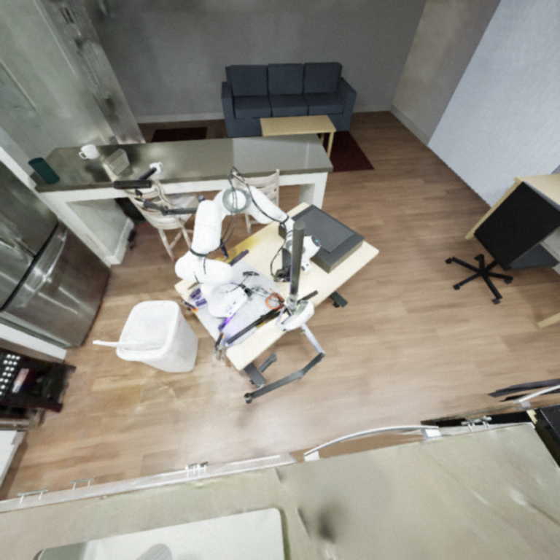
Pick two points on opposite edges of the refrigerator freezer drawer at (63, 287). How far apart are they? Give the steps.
Real size ≈ 81.4 cm
Endpoints: (37, 332), (88, 247)
Size in the image = sqrt((88 - 37)^2 + (332 - 247)^2) = 99 px
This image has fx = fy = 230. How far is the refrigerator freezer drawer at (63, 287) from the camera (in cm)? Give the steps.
Depth = focal length * real size / size in the image = 230 * 81.4 / 99 = 189.1 cm
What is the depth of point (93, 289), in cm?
208.8
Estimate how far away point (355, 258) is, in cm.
153.1
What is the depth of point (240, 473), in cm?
75.8
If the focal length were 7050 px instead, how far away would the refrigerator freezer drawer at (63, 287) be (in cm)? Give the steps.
Depth = focal length * real size / size in the image = 7050 * 81.4 / 99 = 5796.7 cm
